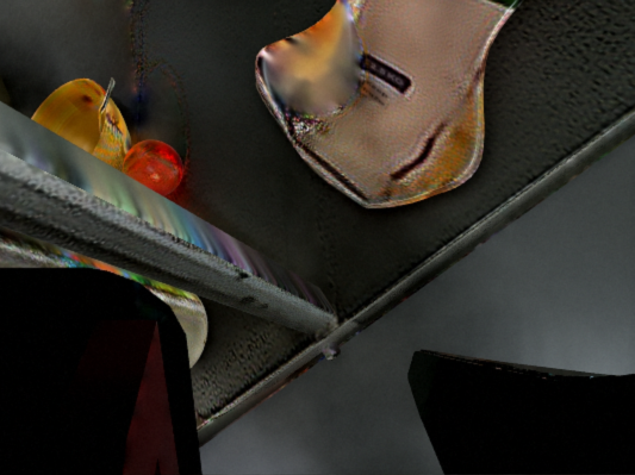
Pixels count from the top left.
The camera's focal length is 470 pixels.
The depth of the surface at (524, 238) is 0.277 m.
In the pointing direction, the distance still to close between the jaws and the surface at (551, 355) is 0.082 m.
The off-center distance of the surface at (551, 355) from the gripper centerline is 0.157 m to the right.
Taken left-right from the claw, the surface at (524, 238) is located 0.156 m to the right.
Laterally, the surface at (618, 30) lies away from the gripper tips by 0.206 m to the right.
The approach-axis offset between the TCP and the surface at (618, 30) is 0.193 m.
